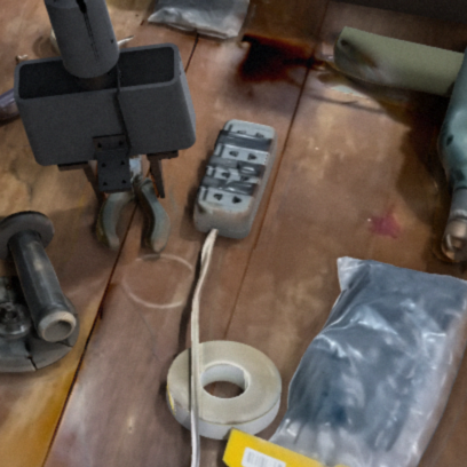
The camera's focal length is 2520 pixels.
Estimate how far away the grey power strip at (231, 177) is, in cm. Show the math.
Actual size: about 5.5 cm
Edges: (204, 168), (264, 188)
Size in pixels = sqrt((264 - 204)^2 + (188 - 168)^2) = 63 px
Distance from the camera = focal length * actual size / size in pixels = 2520 * 5.5 / 63 = 220.0 cm
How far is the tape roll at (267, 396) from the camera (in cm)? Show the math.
Actual size: about 6.6 cm
Edges: (199, 390), (281, 390)
Size in pixels = 281 - 199 = 82 px
Distance from the camera = focal length * actual size / size in pixels = 2520 * 6.6 / 82 = 202.8 cm
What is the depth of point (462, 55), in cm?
230.8
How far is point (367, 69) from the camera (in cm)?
231.3
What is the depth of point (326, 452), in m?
1.971
